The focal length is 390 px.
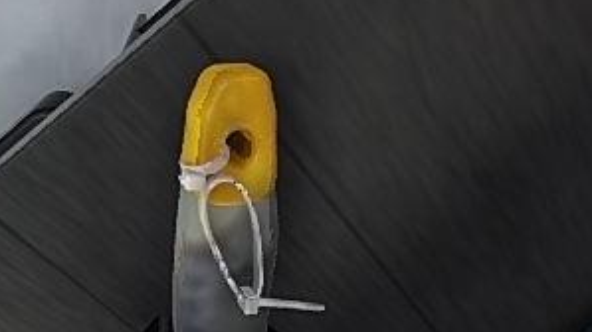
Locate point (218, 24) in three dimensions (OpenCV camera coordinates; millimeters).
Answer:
(-20, -35, 90)

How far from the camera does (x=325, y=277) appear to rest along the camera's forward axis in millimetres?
143

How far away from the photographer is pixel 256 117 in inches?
3.06

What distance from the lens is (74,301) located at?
11.9 centimetres

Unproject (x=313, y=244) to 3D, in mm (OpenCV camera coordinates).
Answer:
(2, 24, 134)

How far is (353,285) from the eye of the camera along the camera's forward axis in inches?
5.83

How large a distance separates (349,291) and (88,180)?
0.095 meters

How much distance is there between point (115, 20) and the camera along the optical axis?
2.628 ft

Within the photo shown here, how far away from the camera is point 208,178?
7.9 centimetres

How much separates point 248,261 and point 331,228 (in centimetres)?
4.7

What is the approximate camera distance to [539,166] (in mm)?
142

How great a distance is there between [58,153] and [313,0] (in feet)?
0.254

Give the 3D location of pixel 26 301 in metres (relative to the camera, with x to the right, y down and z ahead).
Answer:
(-0.090, 0.047, 0.113)

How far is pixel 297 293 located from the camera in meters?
0.143

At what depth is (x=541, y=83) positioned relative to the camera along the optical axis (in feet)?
0.417
